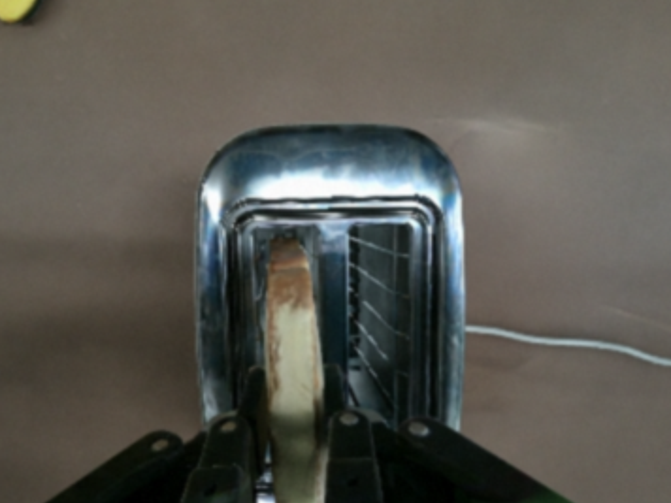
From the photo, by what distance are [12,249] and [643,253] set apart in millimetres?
671

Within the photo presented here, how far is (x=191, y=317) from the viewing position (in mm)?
374

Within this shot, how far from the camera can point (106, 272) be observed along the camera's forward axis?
353 millimetres

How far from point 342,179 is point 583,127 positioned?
35.4 cm

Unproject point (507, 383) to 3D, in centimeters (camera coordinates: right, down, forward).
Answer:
(18.9, 14.8, 44.8)

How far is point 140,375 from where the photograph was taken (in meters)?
0.37

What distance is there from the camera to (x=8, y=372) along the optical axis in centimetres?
34.7

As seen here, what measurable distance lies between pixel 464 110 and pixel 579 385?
1.110ft

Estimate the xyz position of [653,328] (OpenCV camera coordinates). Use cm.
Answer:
(35.7, 8.7, 47.2)

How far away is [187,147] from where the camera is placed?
0.35 meters

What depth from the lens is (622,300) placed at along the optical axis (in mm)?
461

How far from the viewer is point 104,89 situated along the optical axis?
0.33 metres

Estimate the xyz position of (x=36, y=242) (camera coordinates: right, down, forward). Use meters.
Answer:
(-0.298, -0.010, 0.338)

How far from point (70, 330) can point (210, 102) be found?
271mm

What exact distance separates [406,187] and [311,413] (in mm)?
133

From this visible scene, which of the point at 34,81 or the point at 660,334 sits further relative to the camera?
the point at 660,334

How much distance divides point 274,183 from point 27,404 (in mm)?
380

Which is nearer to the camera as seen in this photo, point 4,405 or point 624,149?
point 4,405

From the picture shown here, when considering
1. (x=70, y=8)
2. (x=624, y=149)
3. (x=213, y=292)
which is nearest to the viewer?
(x=213, y=292)

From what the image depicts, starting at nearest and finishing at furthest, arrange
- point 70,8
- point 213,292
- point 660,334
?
point 213,292 < point 70,8 < point 660,334

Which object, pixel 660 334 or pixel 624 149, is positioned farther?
pixel 660 334

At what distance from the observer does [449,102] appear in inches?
15.62

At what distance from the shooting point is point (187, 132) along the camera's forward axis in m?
0.35
